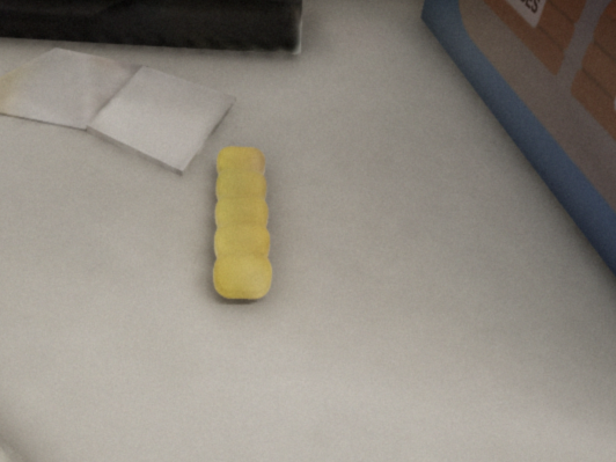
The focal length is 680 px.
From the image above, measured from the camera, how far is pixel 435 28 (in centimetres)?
26.7

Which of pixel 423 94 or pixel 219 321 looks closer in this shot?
pixel 219 321

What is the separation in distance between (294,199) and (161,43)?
91 mm

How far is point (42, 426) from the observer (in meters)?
0.125

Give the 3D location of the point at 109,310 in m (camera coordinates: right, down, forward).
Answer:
(-0.043, 0.017, 0.148)

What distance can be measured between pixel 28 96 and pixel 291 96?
0.269ft

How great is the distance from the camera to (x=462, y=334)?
0.506ft

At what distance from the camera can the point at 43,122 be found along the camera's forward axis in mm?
197

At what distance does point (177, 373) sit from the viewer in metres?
0.138

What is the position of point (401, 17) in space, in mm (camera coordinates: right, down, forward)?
(38, -88, 281)

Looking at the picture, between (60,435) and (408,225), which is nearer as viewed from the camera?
(60,435)

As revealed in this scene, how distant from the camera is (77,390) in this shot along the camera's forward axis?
0.132m

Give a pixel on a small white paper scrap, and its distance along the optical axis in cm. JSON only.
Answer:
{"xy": [75, 82], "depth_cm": 21.4}

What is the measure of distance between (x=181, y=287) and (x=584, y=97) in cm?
11.5

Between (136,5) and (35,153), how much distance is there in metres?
0.071

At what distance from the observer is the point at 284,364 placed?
142 mm

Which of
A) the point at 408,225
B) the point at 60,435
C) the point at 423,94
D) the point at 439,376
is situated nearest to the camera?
the point at 60,435

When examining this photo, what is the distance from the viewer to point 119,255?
0.161 metres

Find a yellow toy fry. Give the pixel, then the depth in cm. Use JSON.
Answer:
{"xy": [244, 183], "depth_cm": 17.2}
